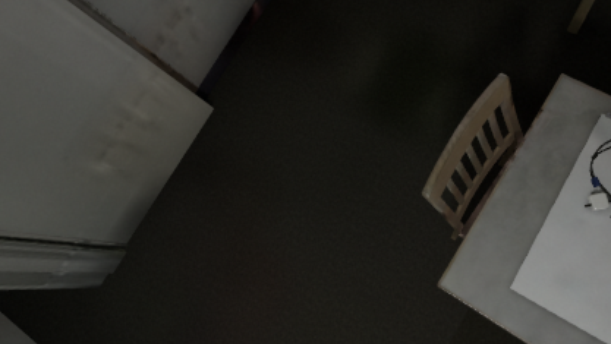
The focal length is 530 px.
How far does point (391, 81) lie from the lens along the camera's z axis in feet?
8.25

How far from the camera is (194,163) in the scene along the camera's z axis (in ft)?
8.84

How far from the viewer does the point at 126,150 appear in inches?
90.67

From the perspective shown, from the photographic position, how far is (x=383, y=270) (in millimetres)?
2357

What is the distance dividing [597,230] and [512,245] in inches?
9.33

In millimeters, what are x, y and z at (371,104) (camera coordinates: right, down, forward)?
(318, -324, 2518)

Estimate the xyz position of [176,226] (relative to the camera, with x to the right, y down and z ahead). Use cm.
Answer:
(-62.6, 26.2, 265.2)

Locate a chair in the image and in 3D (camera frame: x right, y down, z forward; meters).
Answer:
(462, 141), at (0.457, -0.090, 1.519)

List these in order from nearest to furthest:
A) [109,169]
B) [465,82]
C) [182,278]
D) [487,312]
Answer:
[487,312]
[109,169]
[465,82]
[182,278]

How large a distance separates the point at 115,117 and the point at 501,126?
164.9 centimetres

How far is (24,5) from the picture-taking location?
1563 millimetres

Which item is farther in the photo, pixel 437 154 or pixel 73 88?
pixel 437 154

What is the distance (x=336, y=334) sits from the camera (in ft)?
7.73

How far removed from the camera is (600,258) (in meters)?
1.46

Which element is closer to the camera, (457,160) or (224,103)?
(457,160)

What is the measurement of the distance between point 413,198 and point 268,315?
842 mm

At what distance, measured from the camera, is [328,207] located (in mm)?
2475

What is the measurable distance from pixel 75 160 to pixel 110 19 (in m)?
0.55
